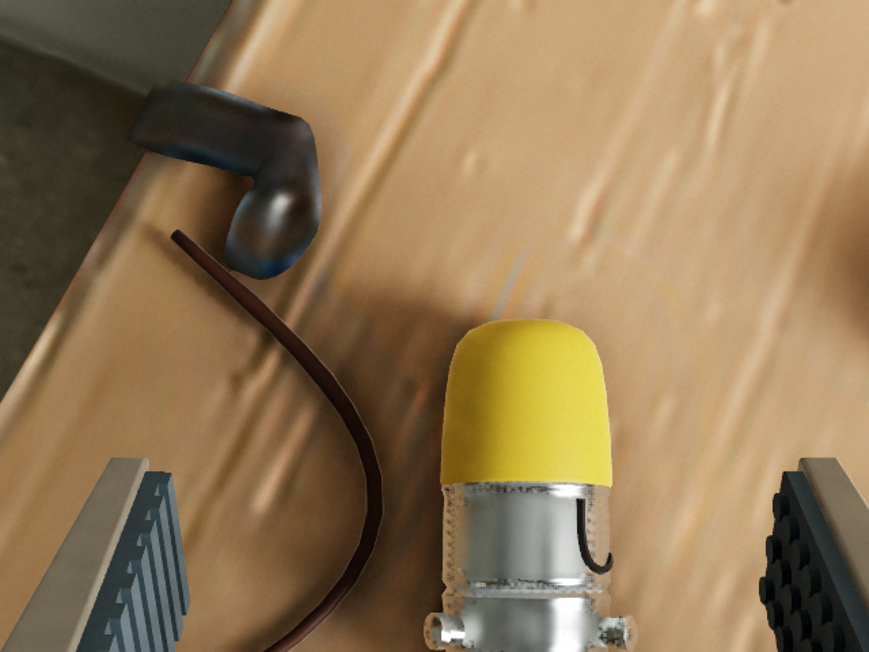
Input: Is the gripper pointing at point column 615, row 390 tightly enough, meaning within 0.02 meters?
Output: nope
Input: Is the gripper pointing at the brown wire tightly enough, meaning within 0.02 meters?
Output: nope
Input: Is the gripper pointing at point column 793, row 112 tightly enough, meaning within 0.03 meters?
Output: nope
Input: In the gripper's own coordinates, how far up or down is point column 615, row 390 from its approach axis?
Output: 0.033 meters down
